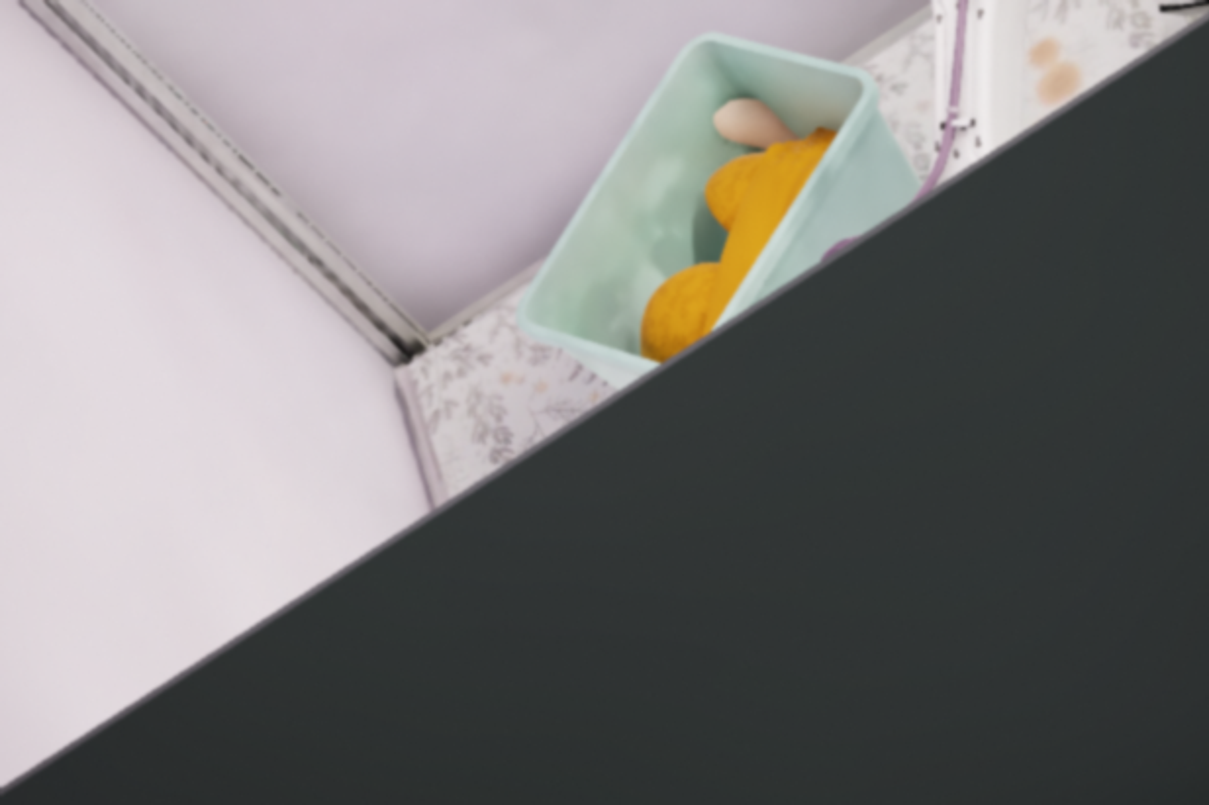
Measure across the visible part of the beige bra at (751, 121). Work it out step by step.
True size: about 6.5 cm
Opposite edges: (715, 113), (793, 132)
Size in pixels = sqrt((793 - 715)^2 + (132 - 113)^2) = 80 px
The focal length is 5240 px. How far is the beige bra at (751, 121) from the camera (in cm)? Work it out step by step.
Depth = focal length * true size / size in pixels = 5240 * 6.5 / 80 = 425.8 cm
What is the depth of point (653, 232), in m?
4.11
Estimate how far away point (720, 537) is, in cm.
284.3
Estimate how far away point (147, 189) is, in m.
4.04
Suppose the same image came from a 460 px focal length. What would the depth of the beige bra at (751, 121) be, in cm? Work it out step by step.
Depth = focal length * true size / size in pixels = 460 * 6.5 / 80 = 37.4 cm
